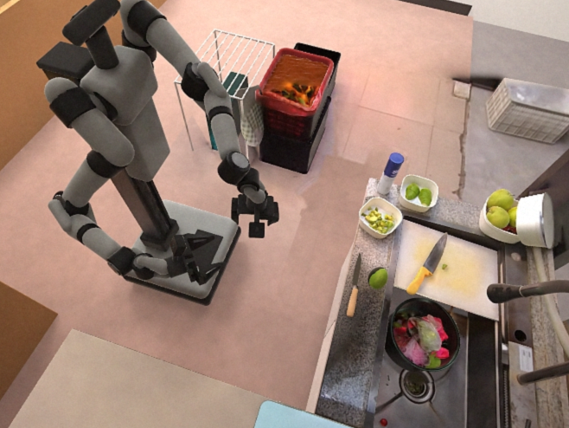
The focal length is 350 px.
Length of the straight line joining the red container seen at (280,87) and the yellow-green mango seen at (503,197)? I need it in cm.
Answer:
137.3
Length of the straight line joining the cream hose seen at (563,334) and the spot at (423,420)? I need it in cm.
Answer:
49.4
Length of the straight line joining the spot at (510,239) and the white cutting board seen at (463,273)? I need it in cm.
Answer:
20.4
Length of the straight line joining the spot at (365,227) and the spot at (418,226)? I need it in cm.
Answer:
21.0
